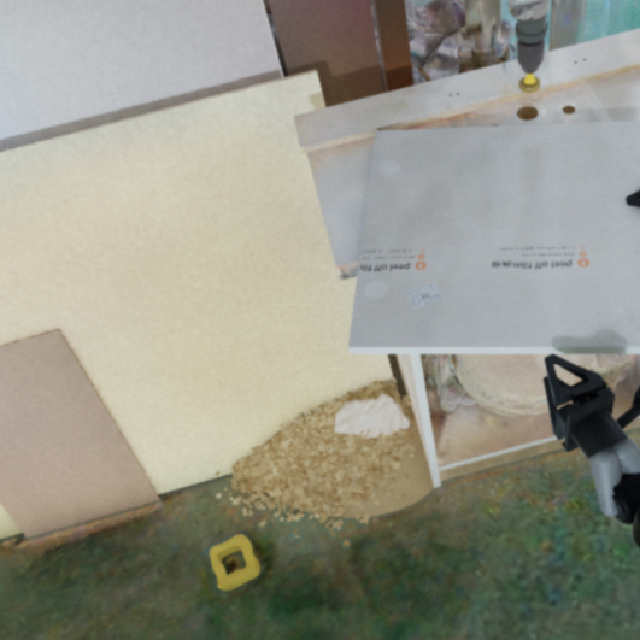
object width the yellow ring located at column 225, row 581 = 0.10 m
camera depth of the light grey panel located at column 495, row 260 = 1.18 m
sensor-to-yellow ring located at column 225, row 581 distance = 1.80 m
